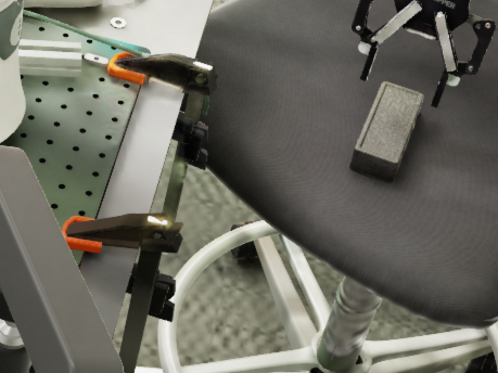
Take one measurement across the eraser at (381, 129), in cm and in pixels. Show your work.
Real span: about 5.1 cm
Endpoints: (364, 122), (408, 141)
Apparent span = sqrt((408 - 364)^2 + (141 - 122)^2) = 48 px
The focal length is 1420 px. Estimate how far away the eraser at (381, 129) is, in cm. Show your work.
Distance = focal length * real span / apparent span = 1420 * 5.1 / 48 = 150.9 cm
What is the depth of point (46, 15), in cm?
146.6
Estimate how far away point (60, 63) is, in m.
1.38
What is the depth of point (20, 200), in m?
0.78
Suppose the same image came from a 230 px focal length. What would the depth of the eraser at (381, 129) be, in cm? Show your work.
Distance = focal length * real span / apparent span = 230 * 5.1 / 48 = 24.4 cm
